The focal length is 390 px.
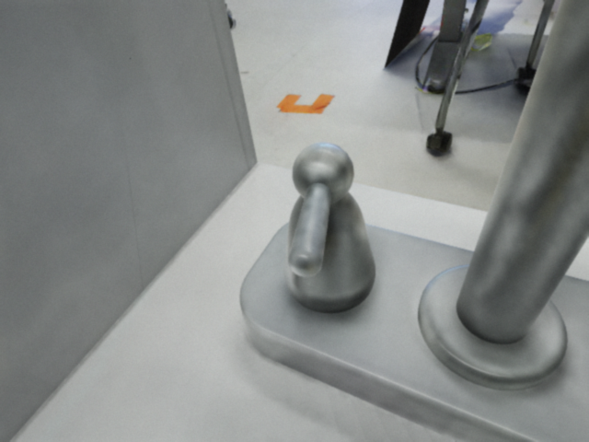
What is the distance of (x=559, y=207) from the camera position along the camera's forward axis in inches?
2.78

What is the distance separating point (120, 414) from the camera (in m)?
0.123

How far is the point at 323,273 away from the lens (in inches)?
4.43

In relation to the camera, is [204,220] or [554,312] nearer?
[554,312]

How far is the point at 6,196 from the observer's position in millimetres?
102

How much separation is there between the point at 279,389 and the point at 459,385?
0.054 meters

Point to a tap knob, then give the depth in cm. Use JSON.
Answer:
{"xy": [321, 233], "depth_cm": 8.6}

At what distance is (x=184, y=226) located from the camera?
0.171 meters

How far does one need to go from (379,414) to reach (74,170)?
0.386 feet

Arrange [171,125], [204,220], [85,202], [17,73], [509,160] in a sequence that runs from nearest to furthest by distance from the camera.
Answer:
[509,160] → [17,73] → [85,202] → [171,125] → [204,220]

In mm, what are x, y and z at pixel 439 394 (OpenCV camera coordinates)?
(38, 46, 102)

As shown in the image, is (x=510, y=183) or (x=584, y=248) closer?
(x=510, y=183)

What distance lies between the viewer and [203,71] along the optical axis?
0.519ft

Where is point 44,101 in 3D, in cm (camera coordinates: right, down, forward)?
(-6.8, -3.2, 10.5)

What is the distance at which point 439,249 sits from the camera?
0.137 meters

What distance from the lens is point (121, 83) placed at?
0.410 feet

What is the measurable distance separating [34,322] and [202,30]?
11.9 centimetres
